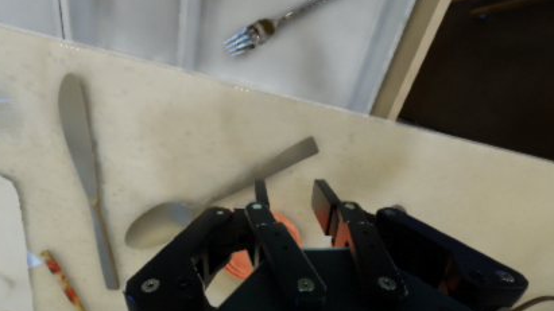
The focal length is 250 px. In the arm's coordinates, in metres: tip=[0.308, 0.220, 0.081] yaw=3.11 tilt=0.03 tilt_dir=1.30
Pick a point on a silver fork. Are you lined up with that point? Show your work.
Silver fork: at (267, 27)
Spot straight below the gripper: (278, 162)
Error right in the picture ≈ -0.004 m
Error up in the picture ≈ 0.119 m
Picture right, in the arm's axes = (cos(yaw), sin(yaw)) = (cos(3.11), sin(3.11)) = (-1.000, 0.032)
Picture up, in the arm's axes = (-sin(yaw), cos(yaw)) = (-0.032, -1.000)
Move = error right × picture right + error up × picture up = -0.004 × (-1.000, 0.032) + 0.119 × (-0.032, -1.000) = (0.000, -0.119) m
Target = tip + move = (0.308, 0.220) + (0.000, -0.119) = (0.308, 0.101) m
Distance to move = √(0.000² + (-0.119)²) = 0.119 m
Lined up (within 0.02 m)? 0.119 ≥ 0.02, so no
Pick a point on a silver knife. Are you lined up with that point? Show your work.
Silver knife: at (68, 86)
Spot straight below the gripper: (278, 162)
Error right in the picture ≈ -0.163 m
Error up in the picture ≈ 0.056 m
Picture right, in the arm's axes = (cos(yaw), sin(yaw)) = (cos(3.11), sin(3.11)) = (-1.000, 0.032)
Picture up, in the arm's axes = (-sin(yaw), cos(yaw)) = (-0.032, -1.000)
Move = error right × picture right + error up × picture up = -0.163 × (-1.000, 0.032) + 0.056 × (-0.032, -1.000) = (0.161, -0.061) m
Target = tip + move = (0.308, 0.220) + (0.161, -0.061) = (0.469, 0.159) m
Distance to move = √(0.161² + (-0.061)²) = 0.172 m
Lined up (within 0.02 m)? 0.172 ≥ 0.02, so no
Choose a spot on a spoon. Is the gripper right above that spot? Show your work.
Spoon: at (175, 216)
Spot straight below the gripper: (278, 162)
Error right in the picture ≈ -0.098 m
Error up in the picture ≈ -0.061 m
Picture right, in the arm's axes = (cos(yaw), sin(yaw)) = (cos(3.11), sin(3.11)) = (-1.000, 0.032)
Picture up, in the arm's axes = (-sin(yaw), cos(yaw)) = (-0.032, -1.000)
Move = error right × picture right + error up × picture up = -0.098 × (-1.000, 0.032) + (-0.061) × (-0.032, -1.000) = (0.100, 0.058) m
Target = tip + move = (0.308, 0.220) + (0.100, 0.058) = (0.408, 0.278) m
Distance to move = √(0.100² + 0.058²) = 0.116 m
Lined up (within 0.02 m)? 0.116 ≥ 0.02, so no
